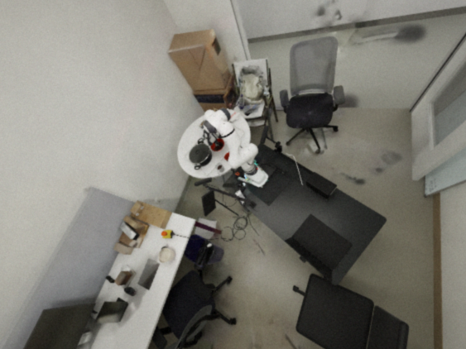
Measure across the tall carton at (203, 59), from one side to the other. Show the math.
Physical size ≈ 57.5 cm
Edges: (178, 69), (222, 52)
Size in the image = sqrt((222 - 178)^2 + (69 - 52)^2) = 47 px
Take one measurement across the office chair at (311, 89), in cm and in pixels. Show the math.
Physical size ≈ 125.2 cm
Edges: (305, 40), (319, 153)
Size in the image = sqrt((319 - 305)^2 + (153 - 40)^2) = 114 px
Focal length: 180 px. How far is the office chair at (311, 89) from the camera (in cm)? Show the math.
Distance from the camera = focal length * physical size / size in the image = 180 * 125.2 / 114 = 197.7 cm
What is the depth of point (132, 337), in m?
1.515
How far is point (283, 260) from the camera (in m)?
2.065
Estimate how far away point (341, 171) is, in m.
2.234
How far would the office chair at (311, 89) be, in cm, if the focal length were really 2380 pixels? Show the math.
Distance from the camera = focal length * physical size / size in the image = 2380 * 125.2 / 114 = 2613.8 cm
